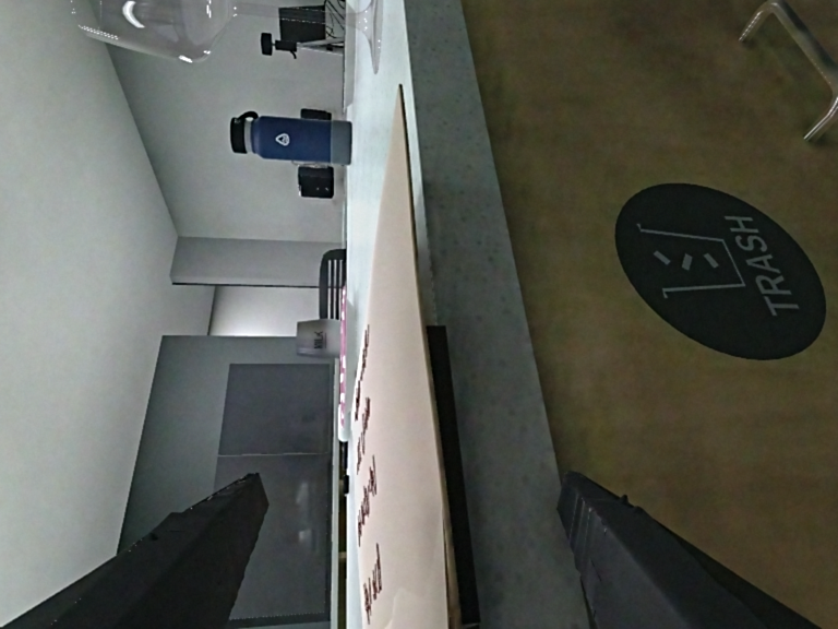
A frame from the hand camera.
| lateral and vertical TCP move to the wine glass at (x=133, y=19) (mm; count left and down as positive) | [204, -107] |
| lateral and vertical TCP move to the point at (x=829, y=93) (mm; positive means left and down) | [-270, -63] |
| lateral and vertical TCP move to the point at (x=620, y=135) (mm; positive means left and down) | [-111, -48] |
